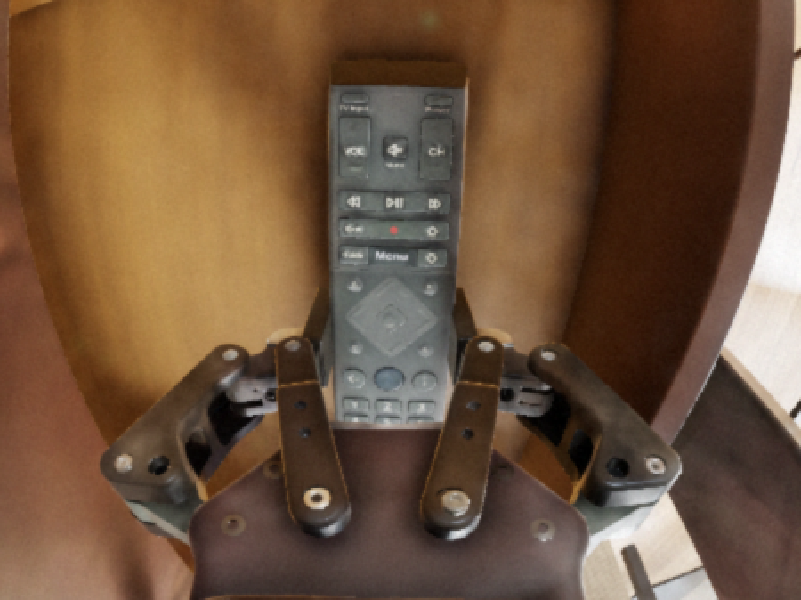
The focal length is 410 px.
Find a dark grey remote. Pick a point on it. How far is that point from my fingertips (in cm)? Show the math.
Where the fingertips would meet: pixel (391, 305), depth ≈ 16.6 cm
Dark grey remote: pixel (403, 227), depth ≈ 13.2 cm
Forward = object depth - fingertip depth = 13.2 - 16.6 = -3.4 cm
Right of the fingertips ≈ 0.4 cm
Down from the fingertips ≈ -3.1 cm
Distance = √(forward² + right² + down²) = √((-3.4)² + 0.4² + (-3.1)²) = 4.6 cm
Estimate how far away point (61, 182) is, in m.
0.154
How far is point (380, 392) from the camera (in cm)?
15.4
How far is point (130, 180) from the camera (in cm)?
15.5
